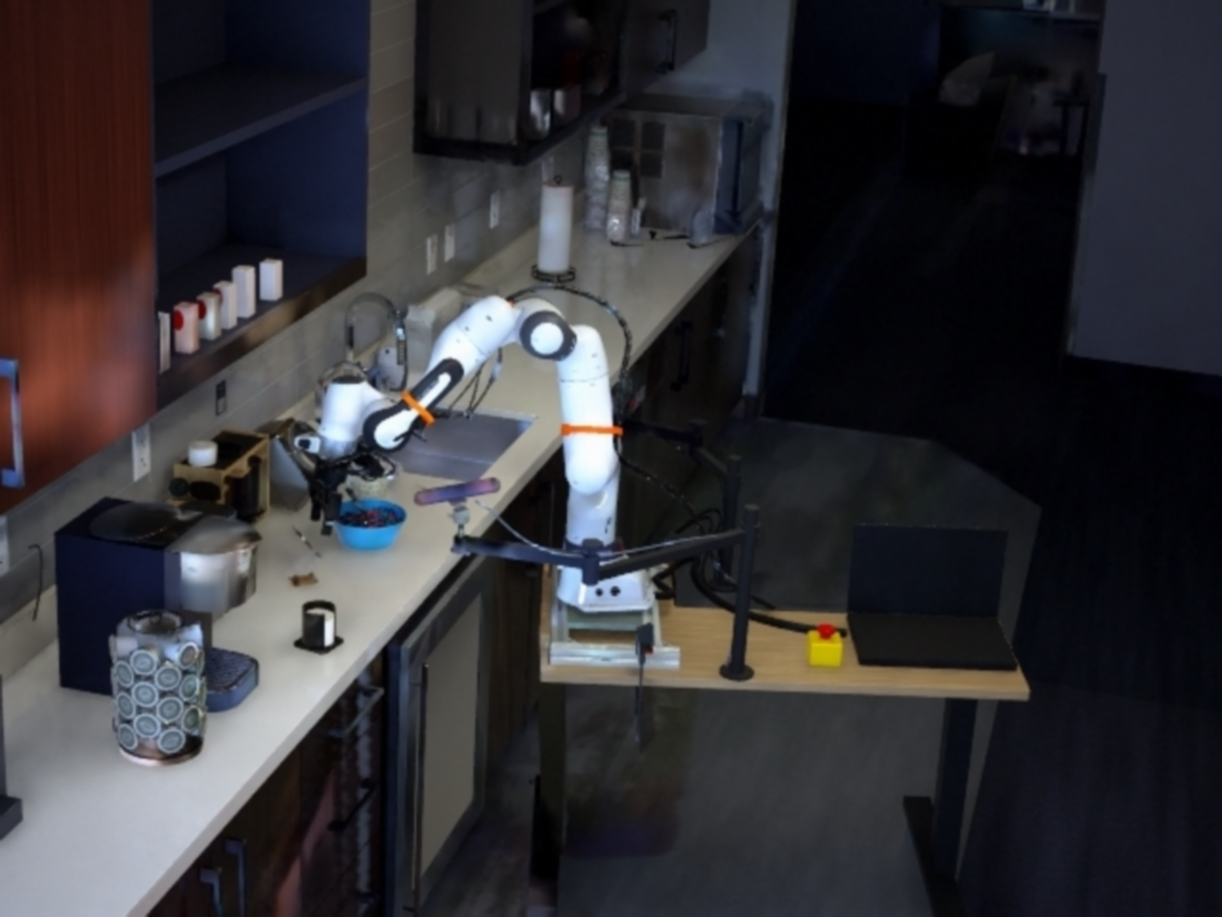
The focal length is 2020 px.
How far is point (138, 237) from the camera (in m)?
3.446
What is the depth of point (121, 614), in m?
3.781
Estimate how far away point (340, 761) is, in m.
4.097
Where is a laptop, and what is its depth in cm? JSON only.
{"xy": [894, 572], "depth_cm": 462.5}
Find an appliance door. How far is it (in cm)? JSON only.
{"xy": [451, 711], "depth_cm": 463.9}
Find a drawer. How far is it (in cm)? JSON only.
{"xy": [325, 824], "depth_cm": 405.6}
